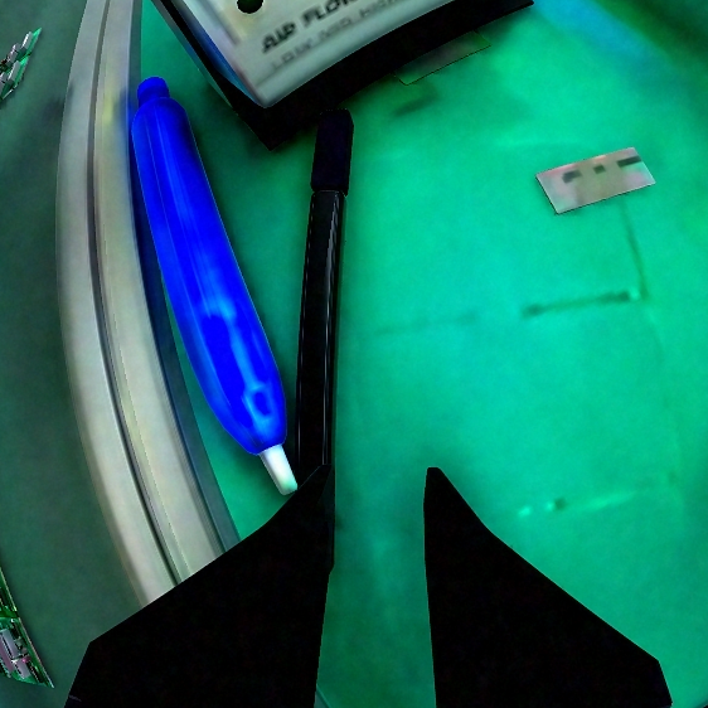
**From the camera, how far is pixel column 347, row 362 in mm? Digits only.**
139

**the depth at the black stick brush at pixel column 318, row 427 in mm? Digits only.**
130

**Estimate the camera's range to the blue solder sucker at pixel column 252, row 420. Report lengths in mm. Digits only.**
118

**Compute the norm of the vector from the black stick brush at pixel column 318, row 427 to pixel column 654, row 578. Report lengths in mm. Digits only.**
135

**depth from camera for pixel column 456, row 221
Report lengths in mm. Digits only.**
138

**Please tell me the depth of pixel column 654, row 578 as seen from the camera. Report lengths in mm. Digits only.**
107

**Which is farther away in this picture, pixel column 69, row 149 or pixel column 630, row 384?**
pixel column 69, row 149

